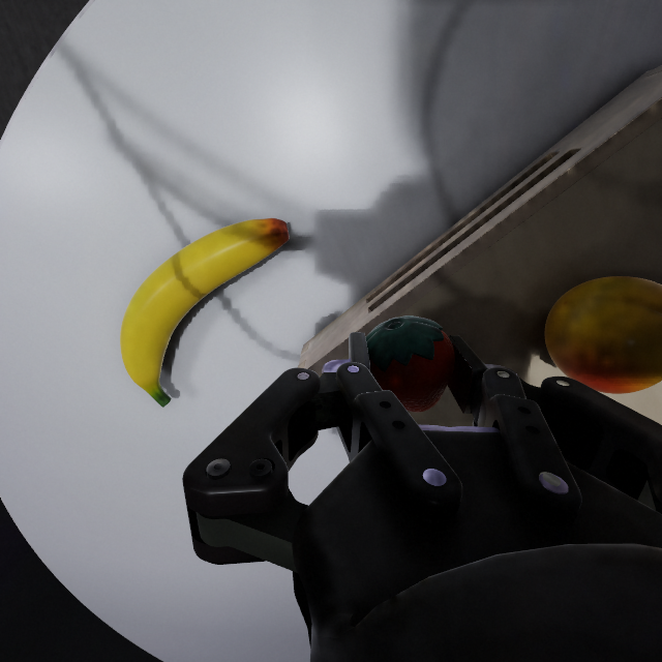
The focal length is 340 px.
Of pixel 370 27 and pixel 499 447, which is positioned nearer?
pixel 499 447

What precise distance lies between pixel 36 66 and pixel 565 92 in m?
1.17

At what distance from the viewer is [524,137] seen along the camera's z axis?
0.717 ft

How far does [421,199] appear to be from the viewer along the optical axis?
235 millimetres

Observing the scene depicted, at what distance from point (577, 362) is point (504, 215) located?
0.285 ft

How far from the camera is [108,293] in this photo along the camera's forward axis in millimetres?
269

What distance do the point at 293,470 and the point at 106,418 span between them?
0.601 feet

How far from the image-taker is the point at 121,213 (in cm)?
24.4

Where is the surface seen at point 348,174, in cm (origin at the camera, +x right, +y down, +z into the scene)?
(1.2, -10.6, 23.0)

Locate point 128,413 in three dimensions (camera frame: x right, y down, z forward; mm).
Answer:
(-187, 76, 315)

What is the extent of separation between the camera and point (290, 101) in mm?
215

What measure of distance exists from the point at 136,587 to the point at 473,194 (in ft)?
1.85

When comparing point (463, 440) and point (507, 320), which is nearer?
point (463, 440)

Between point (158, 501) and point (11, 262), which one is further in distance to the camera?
point (158, 501)

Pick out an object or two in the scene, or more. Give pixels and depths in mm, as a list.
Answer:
- yellow banana [198,273]: 224 mm

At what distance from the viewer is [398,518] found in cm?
7.0

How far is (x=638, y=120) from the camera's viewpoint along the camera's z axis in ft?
0.55

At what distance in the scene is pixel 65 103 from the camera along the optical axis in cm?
21.9
